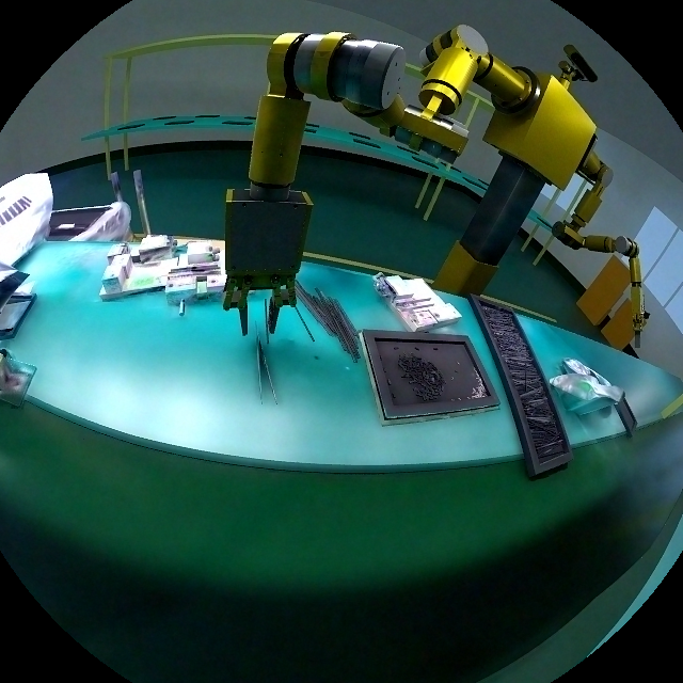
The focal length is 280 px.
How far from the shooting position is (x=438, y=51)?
13.65 inches

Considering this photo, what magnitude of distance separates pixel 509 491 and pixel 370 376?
0.319m

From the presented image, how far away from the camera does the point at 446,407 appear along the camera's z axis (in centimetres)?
42.5

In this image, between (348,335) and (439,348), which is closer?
(348,335)

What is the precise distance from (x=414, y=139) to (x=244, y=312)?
39.2 cm

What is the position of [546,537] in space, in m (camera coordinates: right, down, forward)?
(0.362, 0.345, 0.301)

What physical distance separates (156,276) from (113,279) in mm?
92

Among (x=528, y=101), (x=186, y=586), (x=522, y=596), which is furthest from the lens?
(x=528, y=101)

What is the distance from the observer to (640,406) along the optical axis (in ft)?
2.230

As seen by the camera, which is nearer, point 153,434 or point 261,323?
point 153,434

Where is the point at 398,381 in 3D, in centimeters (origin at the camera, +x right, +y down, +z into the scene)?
(9.4, 6.6, 44.6)

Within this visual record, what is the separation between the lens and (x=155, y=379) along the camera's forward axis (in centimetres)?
33.7

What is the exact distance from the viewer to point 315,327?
48.6 cm

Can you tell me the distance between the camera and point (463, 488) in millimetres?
350

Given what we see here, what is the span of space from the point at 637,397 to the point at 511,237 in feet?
3.229

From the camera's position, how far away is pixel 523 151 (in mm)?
508

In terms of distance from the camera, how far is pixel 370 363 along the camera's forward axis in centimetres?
45.5
